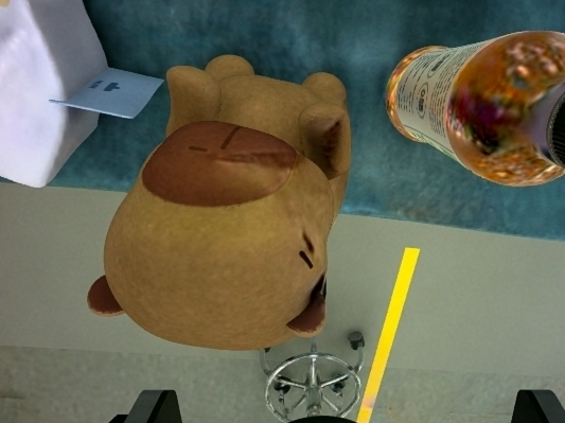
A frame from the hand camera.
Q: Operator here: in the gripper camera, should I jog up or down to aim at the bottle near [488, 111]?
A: up
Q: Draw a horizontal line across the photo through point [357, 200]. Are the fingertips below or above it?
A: below
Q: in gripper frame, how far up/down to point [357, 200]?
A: down 0.037 m
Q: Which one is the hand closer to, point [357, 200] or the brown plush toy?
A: the brown plush toy
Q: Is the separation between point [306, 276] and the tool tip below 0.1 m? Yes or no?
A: yes
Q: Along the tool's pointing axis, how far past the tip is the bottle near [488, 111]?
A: 0.073 m
